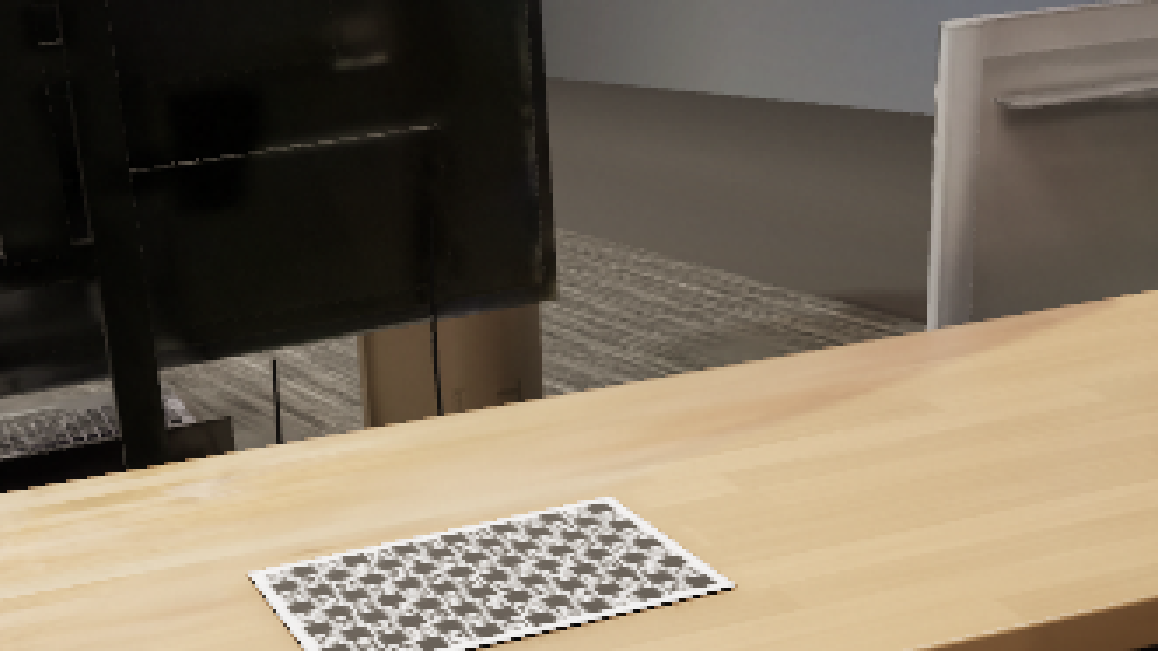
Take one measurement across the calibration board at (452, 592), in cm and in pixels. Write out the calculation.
True span ≈ 29.8 cm
Opposite edges: (287, 628), (678, 545)
Span in the image = √((678 − 287)² + (628 − 545)²) = 400 px
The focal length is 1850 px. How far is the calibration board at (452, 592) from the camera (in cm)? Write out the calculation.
Distance from the camera = focal length × true span ÷ span in the image = 1850 × 29.8 ÷ 400 = 137.8 cm
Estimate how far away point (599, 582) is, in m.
1.312
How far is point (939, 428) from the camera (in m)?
1.558
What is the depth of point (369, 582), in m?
1.346
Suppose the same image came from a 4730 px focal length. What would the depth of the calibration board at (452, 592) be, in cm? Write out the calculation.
Distance from the camera = focal length × true span ÷ span in the image = 4730 × 29.8 ÷ 400 = 352.4 cm
